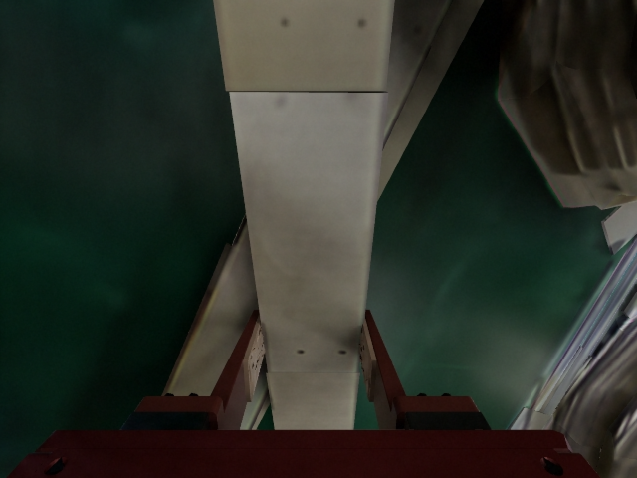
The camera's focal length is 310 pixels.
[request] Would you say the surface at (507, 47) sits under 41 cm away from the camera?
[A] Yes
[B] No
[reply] [A]
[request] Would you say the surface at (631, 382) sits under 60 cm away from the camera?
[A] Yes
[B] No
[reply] [A]
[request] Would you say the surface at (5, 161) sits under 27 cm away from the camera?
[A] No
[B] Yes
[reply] [B]
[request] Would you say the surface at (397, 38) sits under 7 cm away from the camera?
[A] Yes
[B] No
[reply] [B]
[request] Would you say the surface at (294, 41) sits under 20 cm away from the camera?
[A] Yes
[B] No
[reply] [A]
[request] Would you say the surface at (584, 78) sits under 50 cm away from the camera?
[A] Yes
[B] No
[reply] [A]
